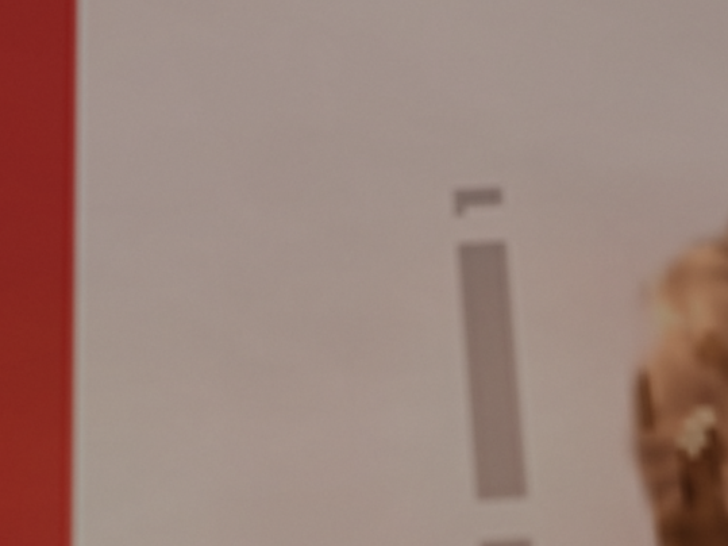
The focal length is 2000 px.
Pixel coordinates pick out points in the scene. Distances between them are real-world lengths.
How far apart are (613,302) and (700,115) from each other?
0.016 metres

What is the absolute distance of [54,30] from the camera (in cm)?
15.0

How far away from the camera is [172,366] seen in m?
0.140

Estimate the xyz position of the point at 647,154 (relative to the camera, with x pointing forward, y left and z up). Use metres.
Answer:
(0.145, -0.021, 0.009)

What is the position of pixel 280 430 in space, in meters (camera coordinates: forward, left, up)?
(0.138, 0.006, -0.011)

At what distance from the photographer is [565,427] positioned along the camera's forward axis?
13.8 centimetres

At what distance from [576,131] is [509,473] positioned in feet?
0.086

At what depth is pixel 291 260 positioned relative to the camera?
0.469 feet

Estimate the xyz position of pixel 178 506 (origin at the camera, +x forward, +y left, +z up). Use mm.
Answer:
(136, 12, -16)

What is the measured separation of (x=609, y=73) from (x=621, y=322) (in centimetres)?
2.0

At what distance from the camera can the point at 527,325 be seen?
0.140 meters

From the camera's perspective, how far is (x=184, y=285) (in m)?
0.142

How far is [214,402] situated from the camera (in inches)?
5.48

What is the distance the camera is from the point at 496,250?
143 millimetres

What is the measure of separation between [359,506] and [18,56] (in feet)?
0.141

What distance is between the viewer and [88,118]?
148 millimetres
